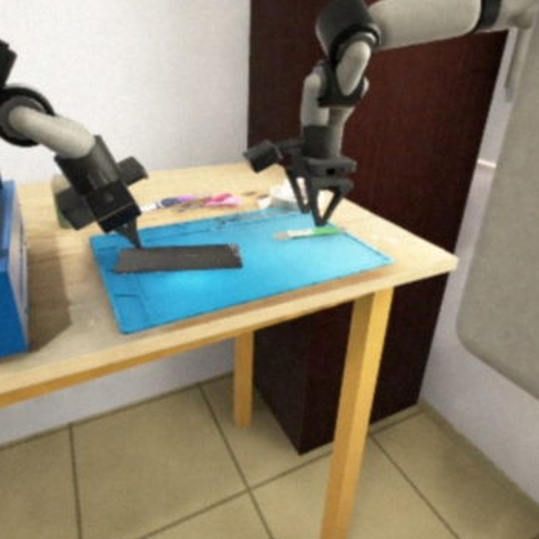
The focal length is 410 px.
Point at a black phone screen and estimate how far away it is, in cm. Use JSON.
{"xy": [232, 258], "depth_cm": 55.3}
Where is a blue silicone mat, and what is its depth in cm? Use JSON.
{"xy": [292, 263], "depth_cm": 55.2}
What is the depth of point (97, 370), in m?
0.459
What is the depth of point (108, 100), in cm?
101.8
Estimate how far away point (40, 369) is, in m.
0.365
